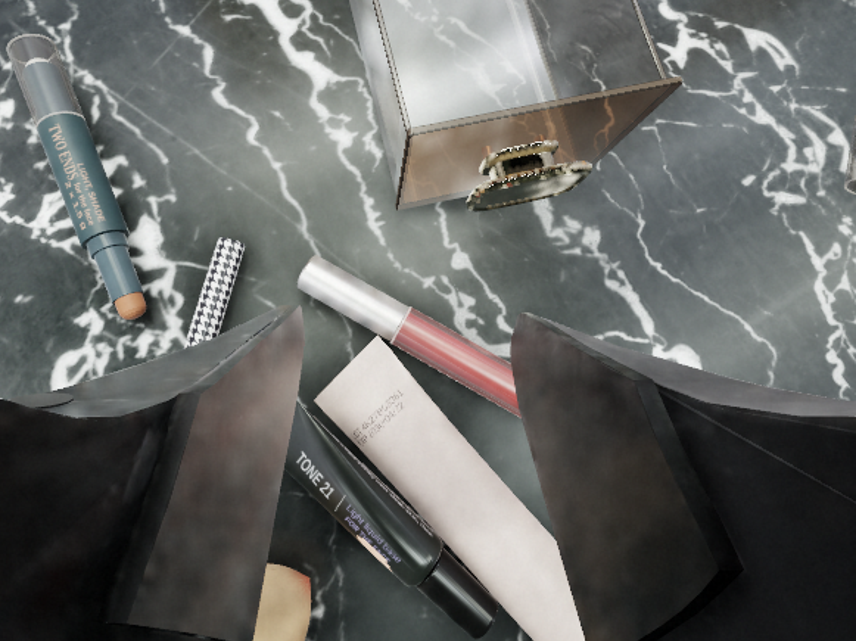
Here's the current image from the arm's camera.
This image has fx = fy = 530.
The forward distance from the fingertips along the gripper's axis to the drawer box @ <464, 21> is 148 mm.
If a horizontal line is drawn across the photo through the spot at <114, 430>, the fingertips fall above it.
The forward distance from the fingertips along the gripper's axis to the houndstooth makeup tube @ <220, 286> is 48 mm.
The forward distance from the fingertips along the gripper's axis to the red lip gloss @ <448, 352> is 26 mm.
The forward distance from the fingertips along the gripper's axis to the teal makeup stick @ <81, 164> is 81 mm.
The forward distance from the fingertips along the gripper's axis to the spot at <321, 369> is 29 mm.
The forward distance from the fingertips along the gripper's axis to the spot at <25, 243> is 67 mm.
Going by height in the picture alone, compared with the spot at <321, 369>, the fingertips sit higher.
